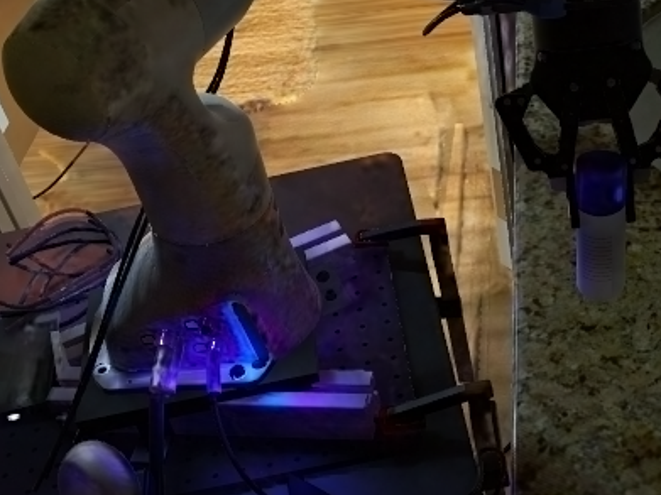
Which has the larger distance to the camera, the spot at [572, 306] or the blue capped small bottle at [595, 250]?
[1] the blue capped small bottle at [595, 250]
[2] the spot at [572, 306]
2
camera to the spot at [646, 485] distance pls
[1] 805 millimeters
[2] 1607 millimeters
1
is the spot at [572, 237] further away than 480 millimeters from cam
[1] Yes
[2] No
1
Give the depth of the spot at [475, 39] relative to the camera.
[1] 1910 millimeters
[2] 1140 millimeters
1
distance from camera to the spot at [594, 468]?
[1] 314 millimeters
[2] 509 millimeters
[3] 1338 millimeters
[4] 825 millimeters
4
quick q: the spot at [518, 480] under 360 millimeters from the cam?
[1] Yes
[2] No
2
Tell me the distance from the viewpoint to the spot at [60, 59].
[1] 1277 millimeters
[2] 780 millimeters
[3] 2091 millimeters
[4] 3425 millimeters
2
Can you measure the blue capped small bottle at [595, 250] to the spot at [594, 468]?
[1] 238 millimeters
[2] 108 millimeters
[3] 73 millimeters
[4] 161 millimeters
4
